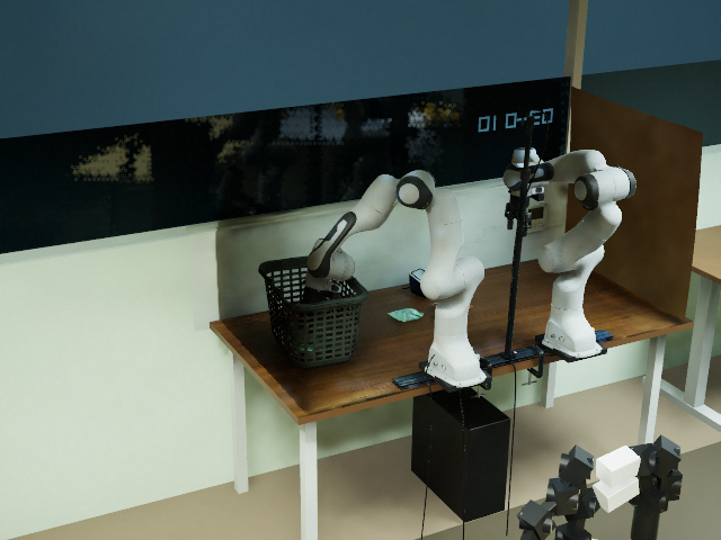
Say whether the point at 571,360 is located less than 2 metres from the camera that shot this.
nope
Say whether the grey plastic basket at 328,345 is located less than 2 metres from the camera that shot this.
nope
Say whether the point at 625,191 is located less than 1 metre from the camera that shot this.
nope
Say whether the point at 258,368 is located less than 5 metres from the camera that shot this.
yep
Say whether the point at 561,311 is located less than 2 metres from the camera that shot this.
nope
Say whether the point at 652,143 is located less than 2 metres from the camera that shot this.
nope
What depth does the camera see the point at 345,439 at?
roughly 4.67 metres
